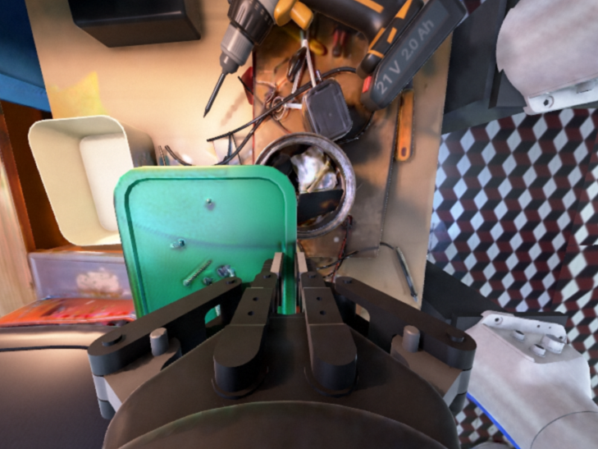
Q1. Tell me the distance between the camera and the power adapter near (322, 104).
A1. about 9 inches

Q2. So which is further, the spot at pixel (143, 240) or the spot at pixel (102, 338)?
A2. the spot at pixel (143, 240)

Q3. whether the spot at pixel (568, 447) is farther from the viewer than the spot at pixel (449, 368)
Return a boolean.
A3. true

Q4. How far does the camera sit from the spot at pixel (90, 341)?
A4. about 4 inches

